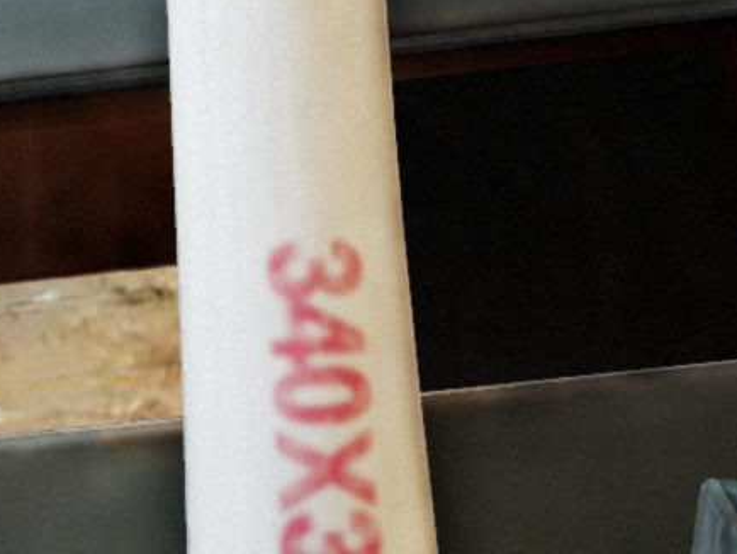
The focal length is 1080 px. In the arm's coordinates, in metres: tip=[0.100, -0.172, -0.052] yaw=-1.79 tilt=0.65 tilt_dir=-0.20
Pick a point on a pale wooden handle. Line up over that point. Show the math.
Pale wooden handle: at (243, 24)
Going straight down, the gripper lands at: (323, 514)
Gap right in the picture ~ -0.007 m
Gap up in the picture ~ 0.064 m
Picture right, in the arm's axes = (cos(yaw), sin(yaw)) = (cos(-1.79), sin(-1.79)) = (-0.217, -0.976)
Picture up, in the arm's axes = (-sin(yaw), cos(yaw)) = (0.976, -0.217)
Move = gap right * picture right + gap up * picture up = -0.007 * (-0.217, -0.976) + 0.064 * (0.976, -0.217) = (0.064, -0.007) m
Target = tip + move = (0.100, -0.172) + (0.064, -0.007) = (0.164, -0.179) m
Distance to move = sqrt(0.064**2 + (-0.007)**2) = 0.064 m
Already lined up (within 0.02 m)? 0.064 >= 0.02, so no
